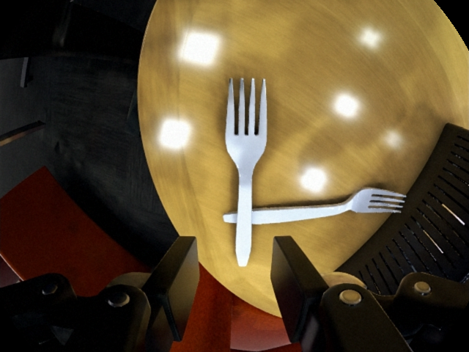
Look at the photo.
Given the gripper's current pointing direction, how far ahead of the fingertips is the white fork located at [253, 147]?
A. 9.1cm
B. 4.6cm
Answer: B
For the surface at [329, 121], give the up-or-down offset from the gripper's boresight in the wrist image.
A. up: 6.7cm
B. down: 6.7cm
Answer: A
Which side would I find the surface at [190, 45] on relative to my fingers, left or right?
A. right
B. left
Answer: B
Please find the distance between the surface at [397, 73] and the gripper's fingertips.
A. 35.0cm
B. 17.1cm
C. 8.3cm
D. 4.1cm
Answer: B
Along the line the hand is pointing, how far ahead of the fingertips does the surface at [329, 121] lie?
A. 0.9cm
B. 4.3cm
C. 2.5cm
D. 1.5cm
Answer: B
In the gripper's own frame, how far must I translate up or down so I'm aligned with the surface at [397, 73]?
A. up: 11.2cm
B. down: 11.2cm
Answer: A
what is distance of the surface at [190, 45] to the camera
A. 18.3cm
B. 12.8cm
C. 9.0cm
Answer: C
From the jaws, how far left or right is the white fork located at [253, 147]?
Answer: Right: 1.1cm
